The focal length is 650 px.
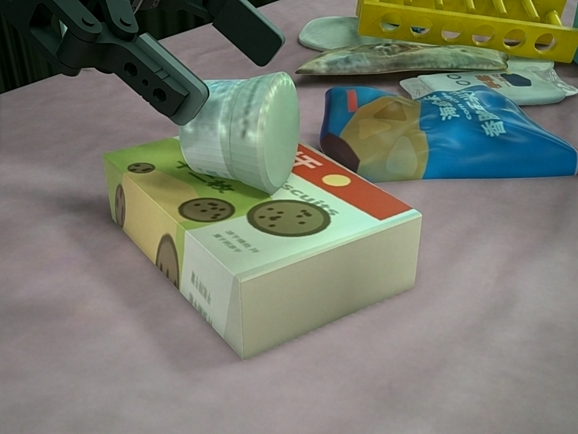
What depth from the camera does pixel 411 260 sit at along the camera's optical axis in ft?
1.046

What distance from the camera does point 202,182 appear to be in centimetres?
33.8

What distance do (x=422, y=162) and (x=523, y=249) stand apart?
3.94 inches

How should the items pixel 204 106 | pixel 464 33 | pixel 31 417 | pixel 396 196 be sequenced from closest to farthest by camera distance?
pixel 31 417 < pixel 204 106 < pixel 396 196 < pixel 464 33

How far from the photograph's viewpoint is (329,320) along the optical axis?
0.996ft

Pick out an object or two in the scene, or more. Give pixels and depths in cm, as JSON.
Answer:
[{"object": "brown snack bag", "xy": [473, 62], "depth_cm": 59.7}, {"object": "small white jar", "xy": [239, 120], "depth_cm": 30.2}, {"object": "blue snack bag", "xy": [379, 118], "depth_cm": 44.8}]

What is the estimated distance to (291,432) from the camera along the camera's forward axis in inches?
9.76

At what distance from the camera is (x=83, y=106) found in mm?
560

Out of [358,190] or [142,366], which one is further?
[358,190]

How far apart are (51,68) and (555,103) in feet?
2.888

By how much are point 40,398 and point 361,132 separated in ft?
0.861

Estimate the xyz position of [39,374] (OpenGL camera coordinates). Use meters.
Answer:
(-0.105, -0.066, -0.276)

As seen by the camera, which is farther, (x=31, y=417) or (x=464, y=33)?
(x=464, y=33)

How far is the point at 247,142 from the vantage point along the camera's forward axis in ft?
0.984

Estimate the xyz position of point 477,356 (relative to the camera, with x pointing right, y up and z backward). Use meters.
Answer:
(0.082, -0.061, -0.284)

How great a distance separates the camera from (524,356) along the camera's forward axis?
28.4 centimetres

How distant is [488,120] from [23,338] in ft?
1.063

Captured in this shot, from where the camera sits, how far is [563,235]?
0.372m
